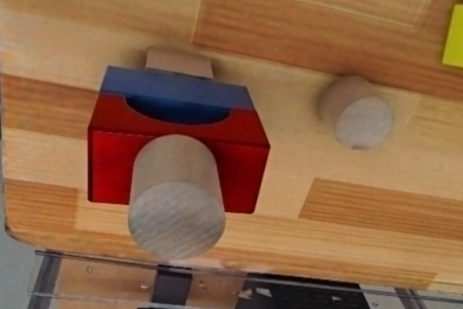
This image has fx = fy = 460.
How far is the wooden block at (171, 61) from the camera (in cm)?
20.5
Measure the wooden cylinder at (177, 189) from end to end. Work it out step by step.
True size ≈ 4.0 cm
Endpoints: (177, 134), (177, 260)
Size in the image = 260 - 134 = 126 px
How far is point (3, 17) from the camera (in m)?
0.20
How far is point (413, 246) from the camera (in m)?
0.31
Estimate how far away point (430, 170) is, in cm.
27.2
